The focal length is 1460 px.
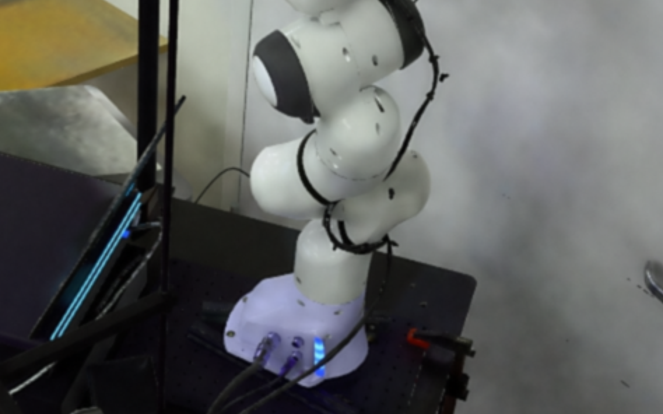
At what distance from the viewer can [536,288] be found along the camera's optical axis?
2.69 meters

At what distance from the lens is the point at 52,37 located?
3221 mm

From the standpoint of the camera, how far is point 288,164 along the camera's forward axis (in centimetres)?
199.8

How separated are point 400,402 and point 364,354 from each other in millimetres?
91

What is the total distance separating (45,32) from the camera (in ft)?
10.60

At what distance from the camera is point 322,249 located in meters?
2.11

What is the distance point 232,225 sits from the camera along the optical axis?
2.56 metres

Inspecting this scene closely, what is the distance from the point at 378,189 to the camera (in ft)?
6.65

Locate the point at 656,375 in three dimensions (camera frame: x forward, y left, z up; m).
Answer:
(2.552, -0.555, -0.287)

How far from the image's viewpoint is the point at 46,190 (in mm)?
2330

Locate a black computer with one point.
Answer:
[21, 246]

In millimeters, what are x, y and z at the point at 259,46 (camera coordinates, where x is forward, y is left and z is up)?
(1749, 87, 193)

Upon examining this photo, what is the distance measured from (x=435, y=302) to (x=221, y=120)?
0.96m

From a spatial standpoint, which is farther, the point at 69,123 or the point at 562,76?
the point at 69,123

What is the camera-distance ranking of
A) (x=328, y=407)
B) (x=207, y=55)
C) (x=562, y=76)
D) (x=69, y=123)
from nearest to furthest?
(x=328, y=407)
(x=562, y=76)
(x=69, y=123)
(x=207, y=55)

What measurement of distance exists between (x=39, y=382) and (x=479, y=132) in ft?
3.06

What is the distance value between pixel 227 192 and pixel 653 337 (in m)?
1.16
